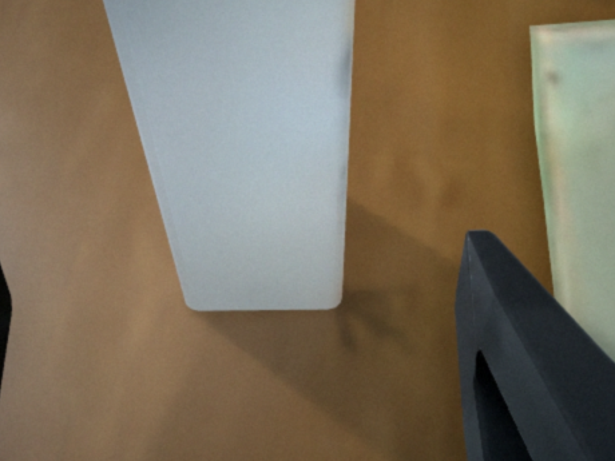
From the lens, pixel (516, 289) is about 94 millimetres away.
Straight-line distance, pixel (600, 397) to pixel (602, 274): 84 millimetres.
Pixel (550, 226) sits 160 millimetres from the camera.
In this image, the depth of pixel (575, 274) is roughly 155 millimetres.
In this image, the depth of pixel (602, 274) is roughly 155 millimetres.
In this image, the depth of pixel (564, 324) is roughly 87 millimetres.
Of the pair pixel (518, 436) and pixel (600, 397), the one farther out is pixel (518, 436).
